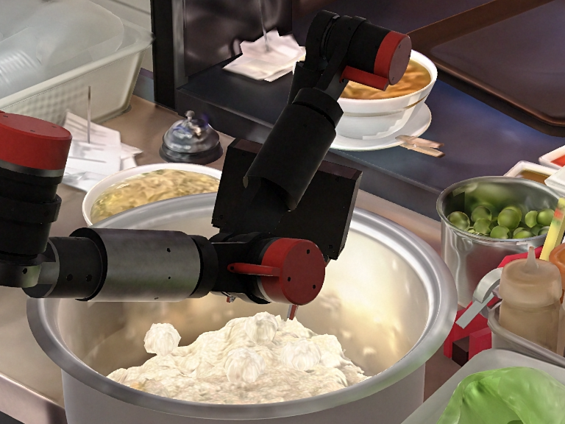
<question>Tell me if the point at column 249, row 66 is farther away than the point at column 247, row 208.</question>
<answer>Yes</answer>
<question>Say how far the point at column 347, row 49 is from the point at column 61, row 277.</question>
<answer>About 0.47 m</answer>
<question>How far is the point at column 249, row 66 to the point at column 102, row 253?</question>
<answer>About 1.19 m</answer>
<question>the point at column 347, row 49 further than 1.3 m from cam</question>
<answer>Yes</answer>
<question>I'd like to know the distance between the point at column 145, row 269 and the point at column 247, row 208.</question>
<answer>About 0.21 m</answer>
